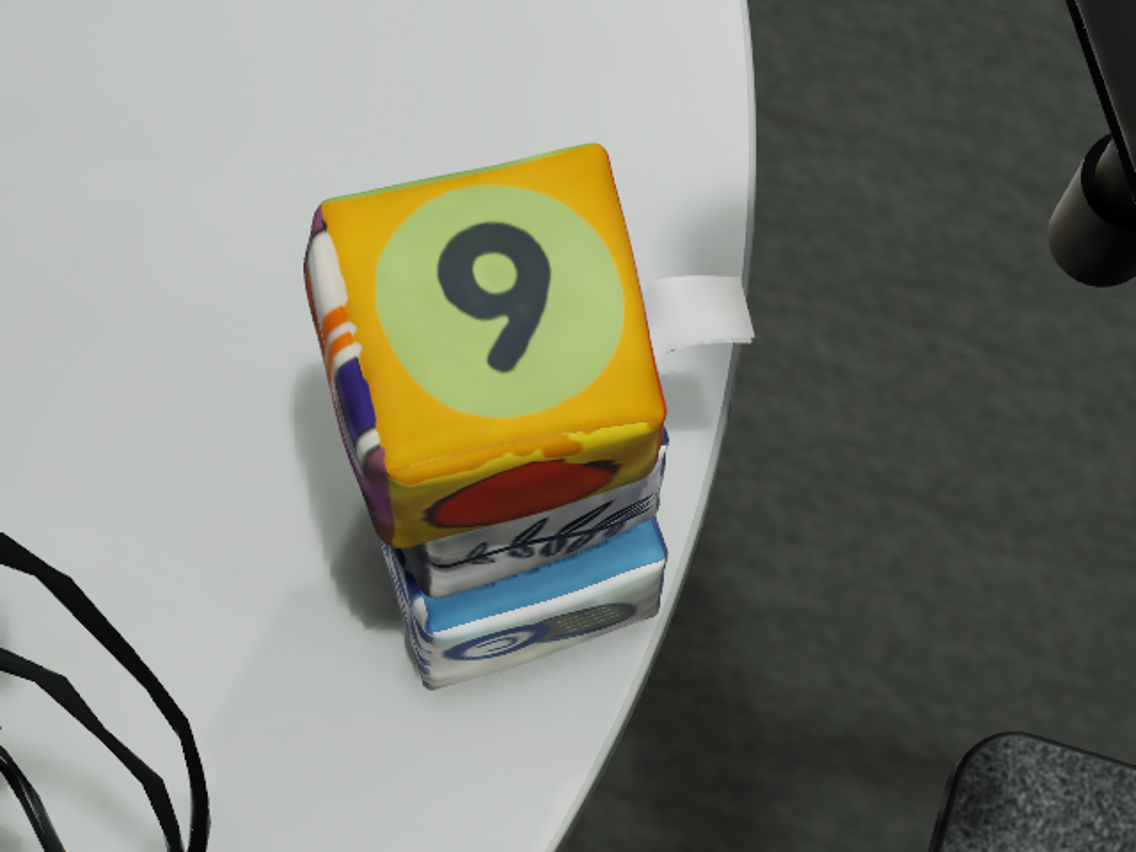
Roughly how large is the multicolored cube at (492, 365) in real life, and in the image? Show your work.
True size ≈ 9.6 cm
Edge pixels: (445, 174), (529, 516)
Size in the image = √((529 − 445)² + (516 − 174)²) = 352 px
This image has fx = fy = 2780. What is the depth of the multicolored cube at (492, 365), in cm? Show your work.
Depth = focal length × true size / size in the image = 2780 × 9.6 / 352 = 75.8 cm
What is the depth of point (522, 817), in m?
0.914
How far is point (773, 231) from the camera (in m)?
1.753
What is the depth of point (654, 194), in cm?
97.8
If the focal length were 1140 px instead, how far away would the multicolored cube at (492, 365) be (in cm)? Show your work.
Depth = focal length × true size / size in the image = 1140 × 9.6 / 352 = 31.1 cm
